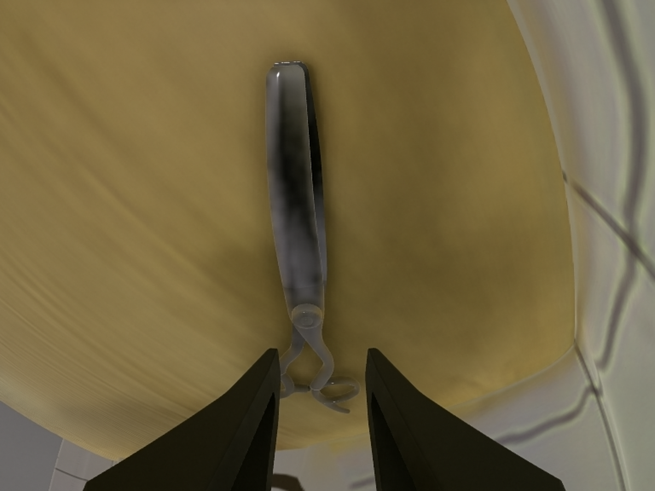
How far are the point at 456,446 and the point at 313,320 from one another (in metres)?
0.062

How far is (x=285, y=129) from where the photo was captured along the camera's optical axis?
6.7 centimetres

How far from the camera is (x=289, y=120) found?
6.5 centimetres

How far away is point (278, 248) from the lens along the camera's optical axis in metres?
0.088

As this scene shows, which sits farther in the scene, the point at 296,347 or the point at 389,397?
the point at 296,347

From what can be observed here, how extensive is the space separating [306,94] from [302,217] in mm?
31

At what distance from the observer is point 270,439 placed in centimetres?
8.3

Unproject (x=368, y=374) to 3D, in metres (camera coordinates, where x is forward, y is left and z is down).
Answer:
(0.099, -0.013, 0.042)

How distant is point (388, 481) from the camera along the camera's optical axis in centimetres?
7.4

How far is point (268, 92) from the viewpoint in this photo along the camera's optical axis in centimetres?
6.1

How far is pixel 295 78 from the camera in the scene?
60mm

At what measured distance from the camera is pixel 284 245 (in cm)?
8.7

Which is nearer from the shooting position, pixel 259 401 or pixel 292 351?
pixel 259 401

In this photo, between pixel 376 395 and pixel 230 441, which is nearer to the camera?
pixel 230 441

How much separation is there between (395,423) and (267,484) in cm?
4.4

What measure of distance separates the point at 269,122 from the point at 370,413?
8.7cm

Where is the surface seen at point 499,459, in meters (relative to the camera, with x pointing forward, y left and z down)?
(0.041, -0.029, 0.036)
